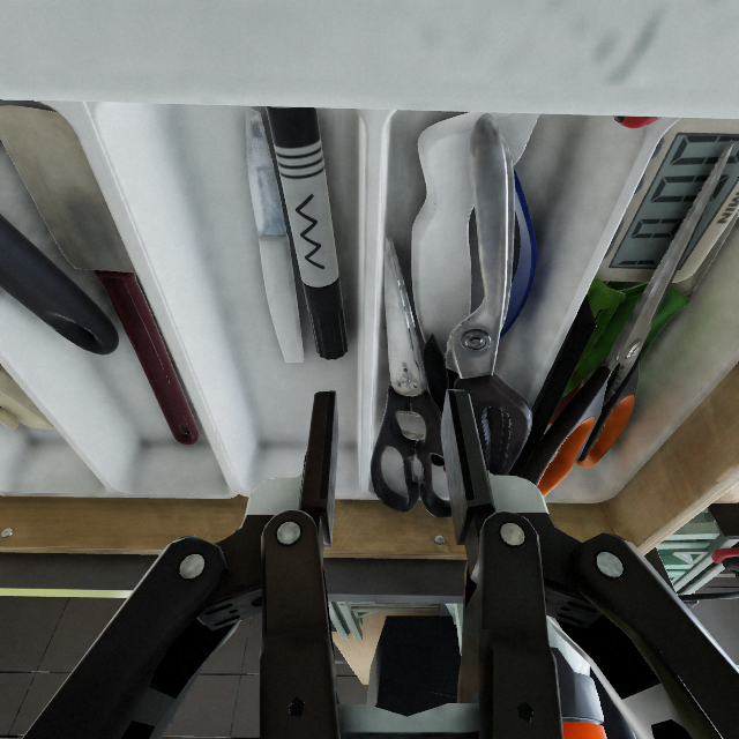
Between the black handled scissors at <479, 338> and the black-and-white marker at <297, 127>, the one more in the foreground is the black-and-white marker.
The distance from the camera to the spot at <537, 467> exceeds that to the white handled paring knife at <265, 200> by 0.057 m.
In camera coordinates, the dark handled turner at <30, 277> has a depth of 0.196 m.
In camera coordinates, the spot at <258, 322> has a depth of 0.261 m.
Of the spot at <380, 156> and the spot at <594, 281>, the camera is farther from the spot at <594, 281>.
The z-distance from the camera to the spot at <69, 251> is 0.216 m.
